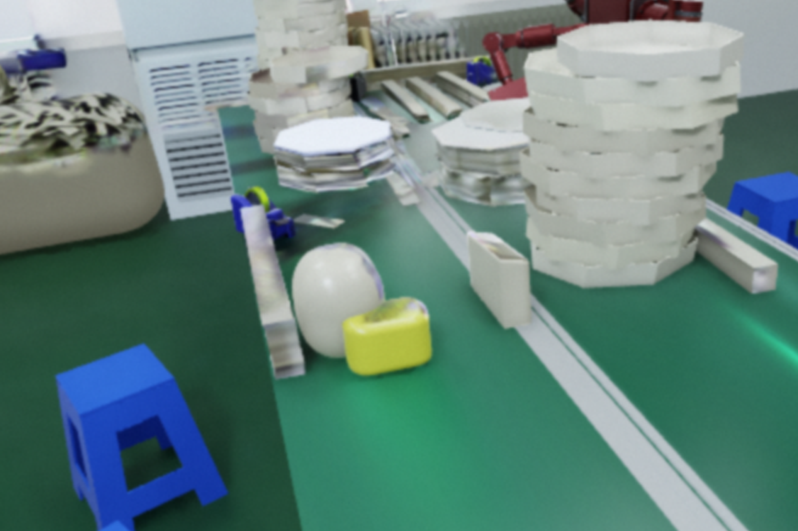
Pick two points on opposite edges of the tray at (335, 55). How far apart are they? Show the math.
Physical size ≈ 33.1 cm
Edge pixels: (270, 71), (368, 56)
Size in the image = sqrt((368 - 270)^2 + (71 - 56)^2) = 99 px
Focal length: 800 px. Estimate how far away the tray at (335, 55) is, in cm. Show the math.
Depth = focal length * physical size / size in the image = 800 * 33.1 / 99 = 267.5 cm
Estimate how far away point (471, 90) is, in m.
3.085
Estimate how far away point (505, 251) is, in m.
1.584
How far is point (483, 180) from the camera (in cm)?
216.7
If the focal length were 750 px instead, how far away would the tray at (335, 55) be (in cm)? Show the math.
Depth = focal length * physical size / size in the image = 750 * 33.1 / 99 = 250.8 cm
